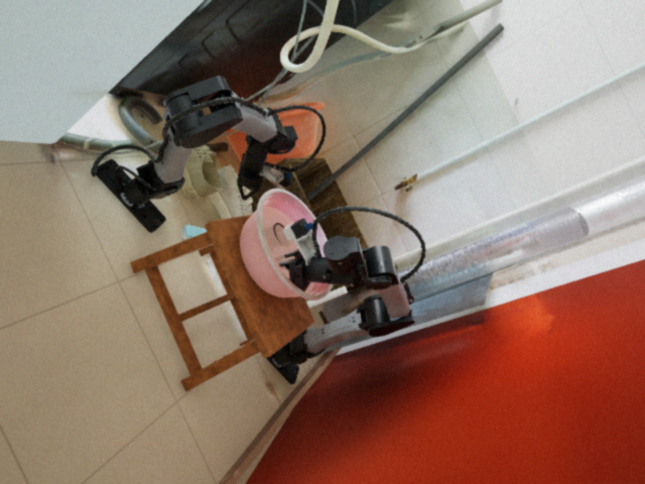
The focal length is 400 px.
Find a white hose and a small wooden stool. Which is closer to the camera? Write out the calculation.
White hose: pixel (331, 15), depth ≈ 69.6 cm
Small wooden stool: pixel (251, 301), depth ≈ 84.0 cm
Depths: 69.6 < 84.0
Closer: white hose
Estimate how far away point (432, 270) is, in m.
1.392
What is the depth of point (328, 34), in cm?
73.2
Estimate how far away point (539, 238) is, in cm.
124.3
